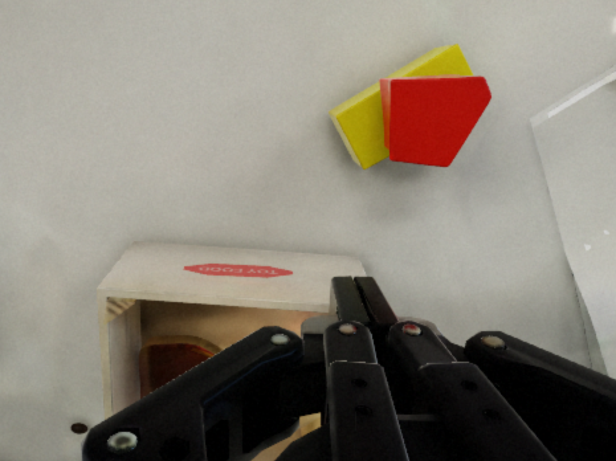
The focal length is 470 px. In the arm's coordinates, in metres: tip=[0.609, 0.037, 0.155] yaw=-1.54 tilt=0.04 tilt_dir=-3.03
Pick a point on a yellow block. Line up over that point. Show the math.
Yellow block: at (362, 117)
Spot straight below the gripper: (321, 215)
Offset right in the picture: about 0.013 m
Offset up in the picture: about 0.056 m
Picture right, in the arm's axes = (cos(yaw), sin(yaw)) = (cos(-1.54), sin(-1.54)) = (0.031, -1.000)
Picture up, in the arm's axes = (-sin(yaw), cos(yaw)) = (1.000, 0.031)
Move = offset right * picture right + offset up * picture up = 0.013 * (0.031, -1.000) + 0.056 * (1.000, 0.031) = (0.056, -0.011) m
Goal = tip + move = (0.609, 0.037) + (0.056, -0.011) = (0.665, 0.026) m
Length of the move = sqrt(0.056^2 + (-0.011)^2) = 0.057 m
Lined up before moving (within 0.02 m)? 0.057 >= 0.02, so no
